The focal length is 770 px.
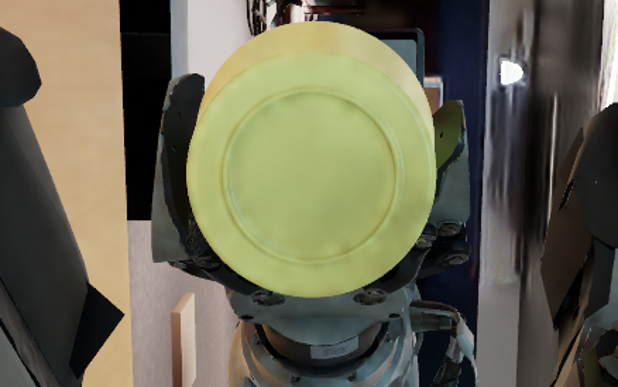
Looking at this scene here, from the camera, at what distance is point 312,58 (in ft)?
0.522

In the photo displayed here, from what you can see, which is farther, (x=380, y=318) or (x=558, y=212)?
(x=380, y=318)

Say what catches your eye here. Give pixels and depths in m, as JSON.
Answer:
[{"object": "yellow plastic cup", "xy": [344, 151], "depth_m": 0.162}]

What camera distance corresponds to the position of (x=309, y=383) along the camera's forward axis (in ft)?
1.141

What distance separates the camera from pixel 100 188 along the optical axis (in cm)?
86.5

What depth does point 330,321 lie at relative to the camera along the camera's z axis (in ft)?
1.037

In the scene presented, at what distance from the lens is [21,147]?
0.104 metres

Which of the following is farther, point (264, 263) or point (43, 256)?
point (264, 263)

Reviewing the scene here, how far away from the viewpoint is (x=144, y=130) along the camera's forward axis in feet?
4.777

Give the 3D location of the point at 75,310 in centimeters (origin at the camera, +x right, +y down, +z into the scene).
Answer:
(-3.7, 1.9, 12.5)

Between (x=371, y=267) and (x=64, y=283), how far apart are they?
6.9 centimetres

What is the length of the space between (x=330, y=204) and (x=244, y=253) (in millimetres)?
21

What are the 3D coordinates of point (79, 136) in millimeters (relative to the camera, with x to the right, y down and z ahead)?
(-233, -59, 794)

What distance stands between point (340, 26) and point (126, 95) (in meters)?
1.274

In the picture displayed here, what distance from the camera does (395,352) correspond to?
1.233 ft

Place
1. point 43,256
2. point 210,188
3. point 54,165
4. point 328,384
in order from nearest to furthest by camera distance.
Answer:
point 43,256 < point 210,188 < point 328,384 < point 54,165

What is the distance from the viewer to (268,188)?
6.45 inches
